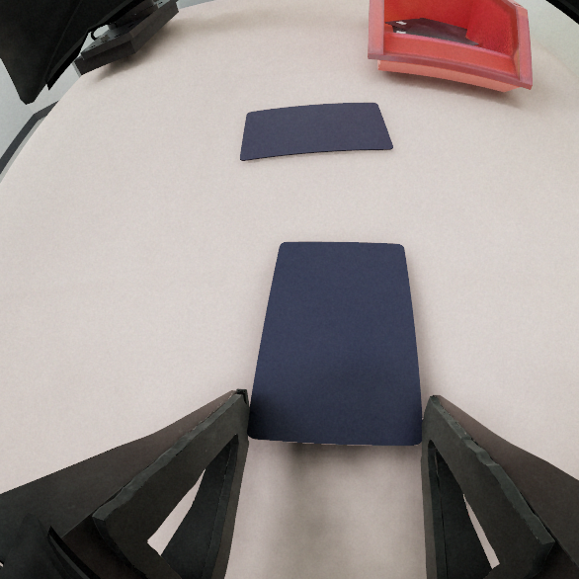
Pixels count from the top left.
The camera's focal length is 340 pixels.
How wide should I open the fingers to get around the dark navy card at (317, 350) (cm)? 5.4
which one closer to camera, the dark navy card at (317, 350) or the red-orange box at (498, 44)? dark navy card
